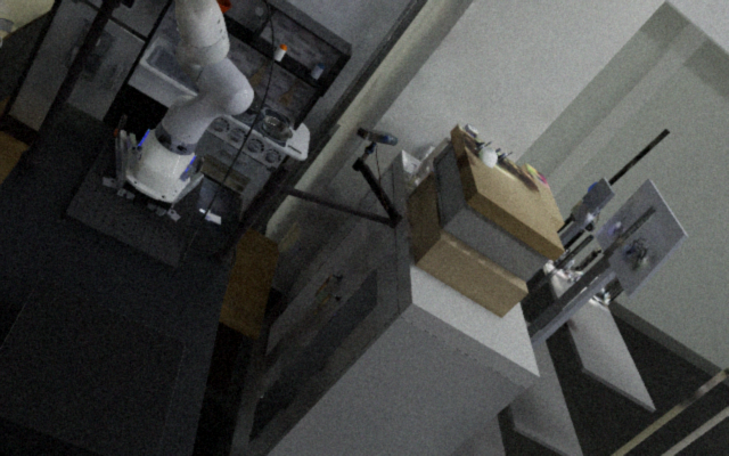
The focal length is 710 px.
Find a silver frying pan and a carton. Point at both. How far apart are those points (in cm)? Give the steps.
Silver frying pan: pixel (284, 132), depth: about 263.3 cm
Carton: pixel (441, 258), depth: about 202.4 cm
Difference across the image: about 67.5 cm
Depth difference = 263.3 - 202.4 = 60.9 cm
Total distance = sqrt(difference across the image^2 + depth difference^2) = sqrt(67.5^2 + 60.9^2) = 90.9 cm
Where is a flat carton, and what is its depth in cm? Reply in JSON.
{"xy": [518, 196], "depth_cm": 213.9}
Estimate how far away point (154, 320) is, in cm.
168.3
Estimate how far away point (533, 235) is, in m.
2.002
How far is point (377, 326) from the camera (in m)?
1.997
